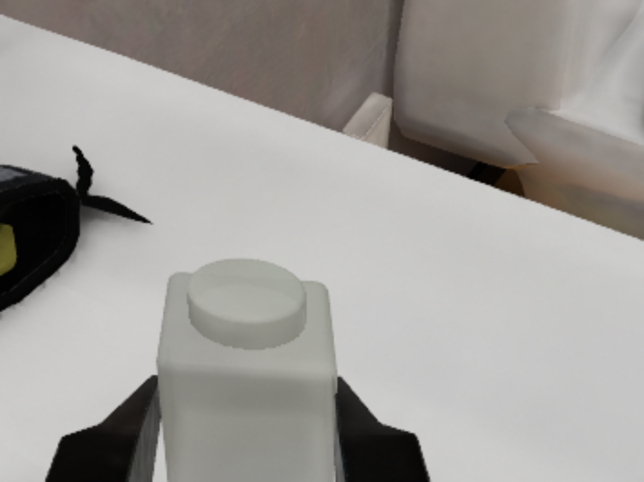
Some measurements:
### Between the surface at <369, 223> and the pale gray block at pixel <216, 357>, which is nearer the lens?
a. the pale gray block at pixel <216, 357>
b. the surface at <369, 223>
a

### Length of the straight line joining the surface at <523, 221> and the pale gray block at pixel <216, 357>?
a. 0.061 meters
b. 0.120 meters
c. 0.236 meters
b

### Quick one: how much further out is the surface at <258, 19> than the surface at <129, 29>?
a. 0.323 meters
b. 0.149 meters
b

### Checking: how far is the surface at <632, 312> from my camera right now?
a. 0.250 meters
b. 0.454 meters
a

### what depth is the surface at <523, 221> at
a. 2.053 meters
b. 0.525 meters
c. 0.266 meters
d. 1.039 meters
c

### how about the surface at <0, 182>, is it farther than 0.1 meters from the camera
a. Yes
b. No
a

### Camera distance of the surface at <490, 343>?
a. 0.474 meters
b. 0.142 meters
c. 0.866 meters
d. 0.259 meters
d

